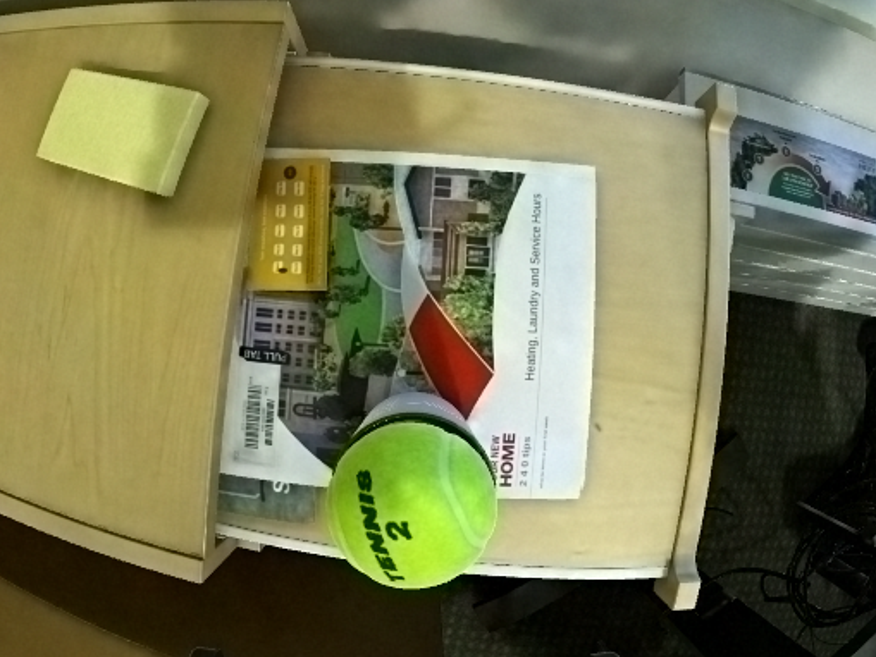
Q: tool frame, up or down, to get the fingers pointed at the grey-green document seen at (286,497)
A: down
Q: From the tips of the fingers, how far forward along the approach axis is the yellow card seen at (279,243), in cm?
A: 24.7
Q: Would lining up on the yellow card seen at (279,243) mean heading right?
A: no
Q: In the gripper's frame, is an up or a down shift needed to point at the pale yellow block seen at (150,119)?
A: up
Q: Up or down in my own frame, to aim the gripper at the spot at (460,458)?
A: up
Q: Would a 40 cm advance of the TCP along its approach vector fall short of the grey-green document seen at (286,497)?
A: no
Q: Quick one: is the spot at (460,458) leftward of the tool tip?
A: no
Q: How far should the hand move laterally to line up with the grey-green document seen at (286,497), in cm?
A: left: 8.6
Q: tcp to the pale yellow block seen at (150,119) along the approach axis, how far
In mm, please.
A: 214
